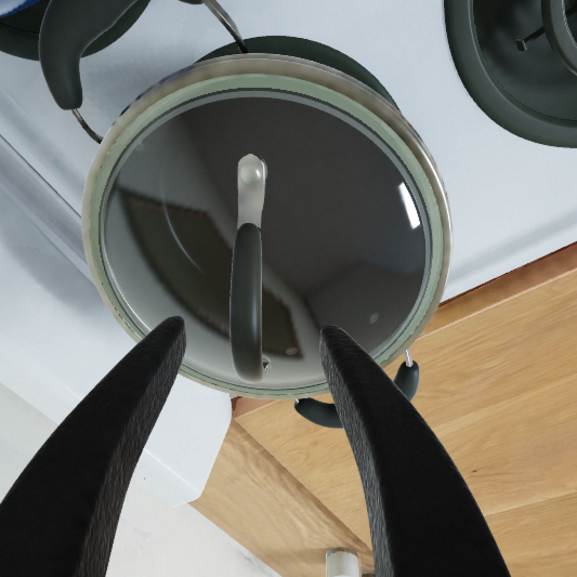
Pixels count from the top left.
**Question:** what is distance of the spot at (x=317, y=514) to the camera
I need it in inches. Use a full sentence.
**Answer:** The z-distance from the camera to the spot at (x=317, y=514) is 19.6 inches.

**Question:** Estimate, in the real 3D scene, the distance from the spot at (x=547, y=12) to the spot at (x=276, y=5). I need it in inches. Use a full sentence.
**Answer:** The vector from the spot at (x=547, y=12) to the spot at (x=276, y=5) has a length of 5.6 inches.

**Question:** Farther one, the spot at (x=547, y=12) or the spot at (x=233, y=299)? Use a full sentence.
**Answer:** Of the pair the spot at (x=547, y=12) and the spot at (x=233, y=299), the one farther out is the spot at (x=547, y=12).

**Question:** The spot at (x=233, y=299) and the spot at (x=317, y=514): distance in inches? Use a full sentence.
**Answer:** distance from the spot at (x=233, y=299) to the spot at (x=317, y=514) is roughly 17.8 inches

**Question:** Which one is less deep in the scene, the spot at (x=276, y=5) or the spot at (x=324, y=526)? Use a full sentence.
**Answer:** The spot at (x=276, y=5) and the spot at (x=324, y=526) differ in depth, and the closer of them is the spot at (x=276, y=5).

